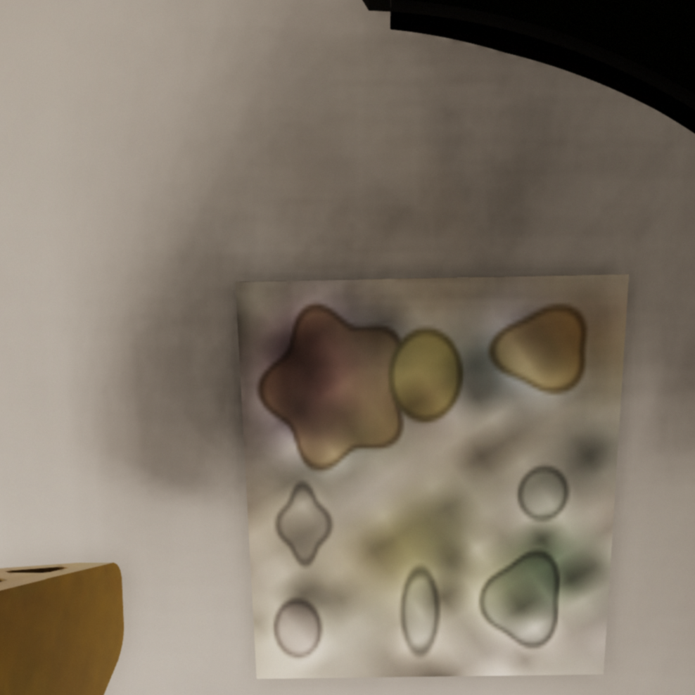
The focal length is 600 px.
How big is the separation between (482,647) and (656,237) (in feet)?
0.277

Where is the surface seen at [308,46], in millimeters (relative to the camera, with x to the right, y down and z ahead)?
(-7, -51, 101)

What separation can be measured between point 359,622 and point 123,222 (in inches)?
3.44

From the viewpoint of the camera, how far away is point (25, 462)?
114mm

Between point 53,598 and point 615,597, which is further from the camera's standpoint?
point 615,597

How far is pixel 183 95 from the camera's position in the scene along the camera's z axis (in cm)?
10.2

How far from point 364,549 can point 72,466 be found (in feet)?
0.190

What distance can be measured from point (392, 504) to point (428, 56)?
79mm

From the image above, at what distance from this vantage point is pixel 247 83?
10.2 cm

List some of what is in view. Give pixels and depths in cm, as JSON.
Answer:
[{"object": "sticker sheet", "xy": [501, 446], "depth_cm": 11.0}]

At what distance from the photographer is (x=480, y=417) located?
110mm

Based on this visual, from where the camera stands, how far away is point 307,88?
0.102 meters

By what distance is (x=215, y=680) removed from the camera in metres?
0.123

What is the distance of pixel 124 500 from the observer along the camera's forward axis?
0.116 meters

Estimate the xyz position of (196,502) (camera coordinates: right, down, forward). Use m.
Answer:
(-0.029, 0.030, 0.116)

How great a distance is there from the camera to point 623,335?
10.7 cm
